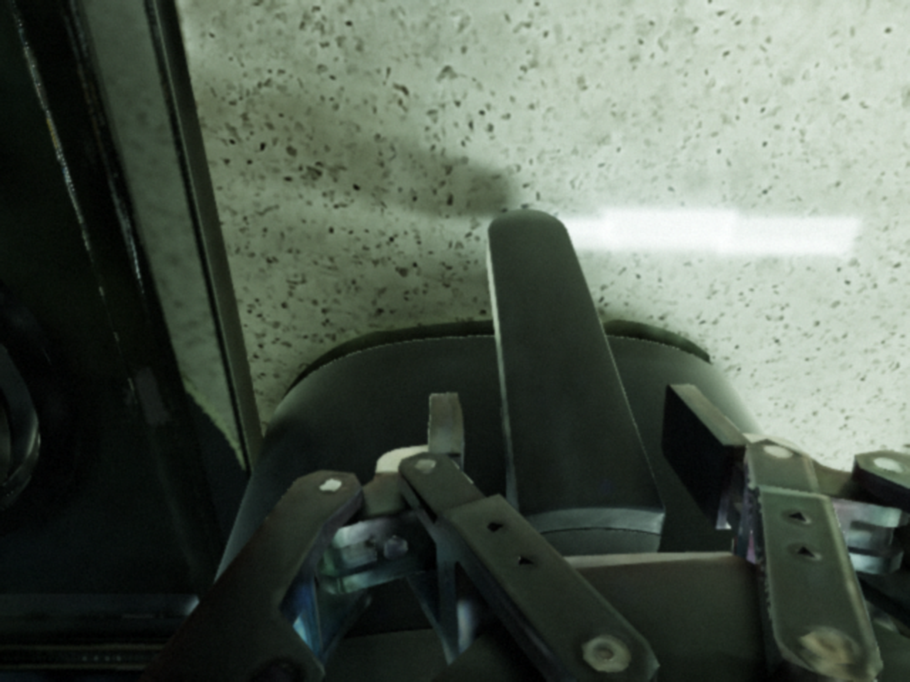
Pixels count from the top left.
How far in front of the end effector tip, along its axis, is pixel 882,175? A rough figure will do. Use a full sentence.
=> The approach depth from the fingertips to pixel 882,175 is about 10 cm.
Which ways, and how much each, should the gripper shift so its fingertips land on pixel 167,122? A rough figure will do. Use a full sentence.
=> Relative to the gripper's fingertips, pixel 167,122 is positioned 13 cm left, 8 cm up and 8 cm forward.
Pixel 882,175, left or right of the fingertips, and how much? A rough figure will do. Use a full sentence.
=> Relative to the jaws, the side-to-side position of pixel 882,175 is 15 cm right.
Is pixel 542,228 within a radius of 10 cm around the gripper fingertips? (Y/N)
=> Y.
